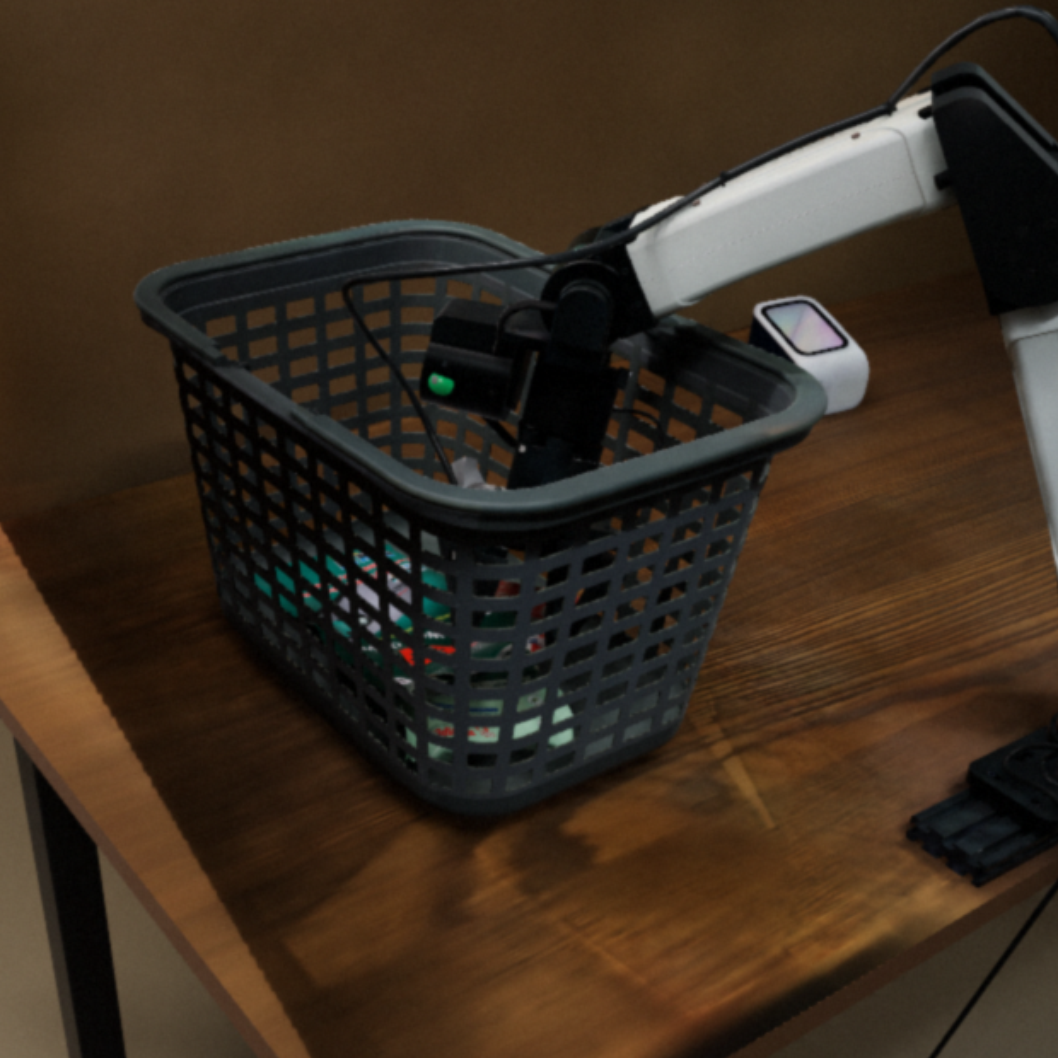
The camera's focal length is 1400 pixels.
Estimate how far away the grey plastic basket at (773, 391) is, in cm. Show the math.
Physical size: about 40.1 cm
Edge pixels: (179, 386), (713, 633)
Size in pixels = sqrt((713 - 179)^2 + (633 - 386)^2) = 588 px
Depth = focal length * physical size / size in pixels = 1400 * 40.1 / 588 = 95.5 cm
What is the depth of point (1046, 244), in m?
0.757
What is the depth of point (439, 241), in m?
1.100
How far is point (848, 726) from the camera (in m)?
1.046
